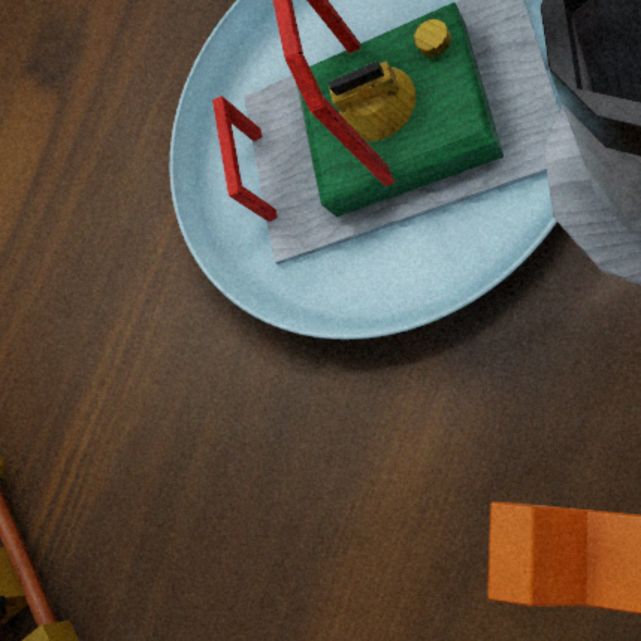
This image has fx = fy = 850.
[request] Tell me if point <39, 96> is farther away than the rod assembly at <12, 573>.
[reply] yes
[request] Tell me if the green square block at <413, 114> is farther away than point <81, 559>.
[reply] no
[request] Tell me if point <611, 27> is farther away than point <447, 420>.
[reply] no
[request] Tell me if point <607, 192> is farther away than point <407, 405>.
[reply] no
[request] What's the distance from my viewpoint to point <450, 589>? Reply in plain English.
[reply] Along the camera's viewing axis, point <450, 589> is 0.321 m out.
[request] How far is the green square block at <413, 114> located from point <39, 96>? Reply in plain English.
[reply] A straight line from the green square block at <413, 114> to point <39, 96> would be 0.235 m long.
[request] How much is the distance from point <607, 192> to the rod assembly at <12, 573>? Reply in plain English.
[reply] In the real scene, point <607, 192> and the rod assembly at <12, 573> are separated by 0.317 m, point to point.
